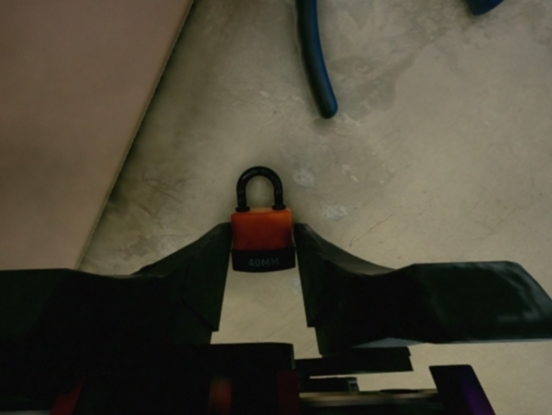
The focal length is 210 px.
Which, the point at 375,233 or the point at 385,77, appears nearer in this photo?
the point at 385,77

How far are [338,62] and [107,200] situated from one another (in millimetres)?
189

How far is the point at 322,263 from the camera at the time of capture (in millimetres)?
87

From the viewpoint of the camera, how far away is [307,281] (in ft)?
0.376

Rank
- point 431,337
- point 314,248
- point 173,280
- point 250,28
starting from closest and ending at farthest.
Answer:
point 431,337, point 173,280, point 314,248, point 250,28

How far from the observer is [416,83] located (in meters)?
0.139

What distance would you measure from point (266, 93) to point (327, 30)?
51mm

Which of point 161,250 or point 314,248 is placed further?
point 161,250

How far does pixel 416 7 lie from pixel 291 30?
0.075 m

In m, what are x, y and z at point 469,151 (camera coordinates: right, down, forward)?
(0.137, -0.040, 0.151)

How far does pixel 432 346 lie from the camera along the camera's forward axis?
200 millimetres

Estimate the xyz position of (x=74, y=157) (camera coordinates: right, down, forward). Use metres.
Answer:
(-0.093, -0.023, 0.094)

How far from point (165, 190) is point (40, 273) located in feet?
0.413

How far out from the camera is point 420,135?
14.8cm

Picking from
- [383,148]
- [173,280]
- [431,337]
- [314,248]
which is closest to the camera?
[431,337]

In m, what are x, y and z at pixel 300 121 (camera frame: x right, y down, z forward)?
(0.016, -0.058, 0.143)

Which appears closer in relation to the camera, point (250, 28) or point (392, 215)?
point (250, 28)

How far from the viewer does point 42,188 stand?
0.086 m

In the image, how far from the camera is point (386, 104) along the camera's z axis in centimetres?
14.1

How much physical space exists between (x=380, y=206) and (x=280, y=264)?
0.291 feet

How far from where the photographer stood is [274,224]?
140 mm

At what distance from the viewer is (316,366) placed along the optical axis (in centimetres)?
6.8

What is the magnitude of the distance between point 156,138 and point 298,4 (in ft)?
0.381
